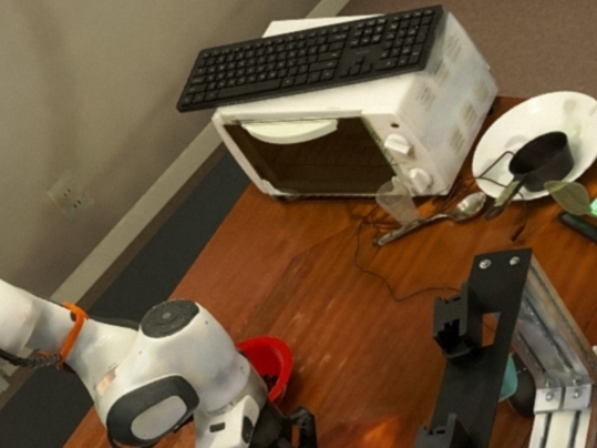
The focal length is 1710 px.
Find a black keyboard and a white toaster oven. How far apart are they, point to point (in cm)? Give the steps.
Black keyboard: at (362, 63), depth ≈ 257.1 cm
White toaster oven: at (403, 131), depth ≈ 250.3 cm
Offset across the image ≈ 12.0 cm
Depth offset = 257.1 − 250.3 = 6.8 cm
Total distance = √(offset across the image² + depth offset²) = √(12.0² + 6.8²) = 13.8 cm
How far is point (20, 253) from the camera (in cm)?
400.4
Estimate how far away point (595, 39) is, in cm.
402.1
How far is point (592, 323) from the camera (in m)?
2.31
